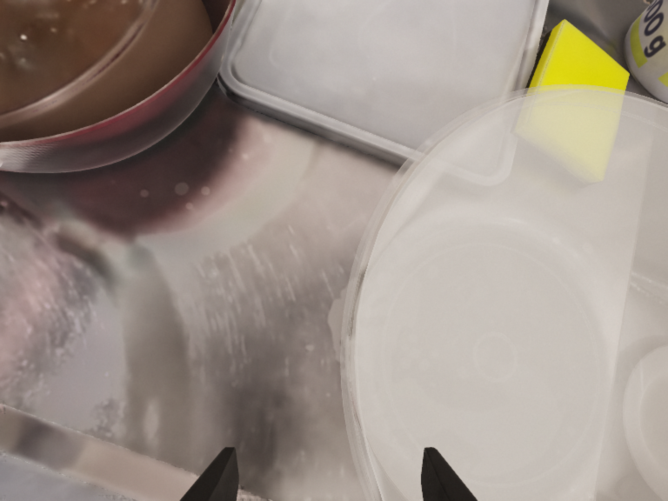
Question: How far from the camera would you say the point at (156,389) is (cm)?
Answer: 25.6

Question: Report the depth value at the point at (645,62). (Unit: cm)
Answer: 37.0

Question: For the log: distance between the point at (5,331) and the point at (230,156) (cm)?
Answer: 17.5

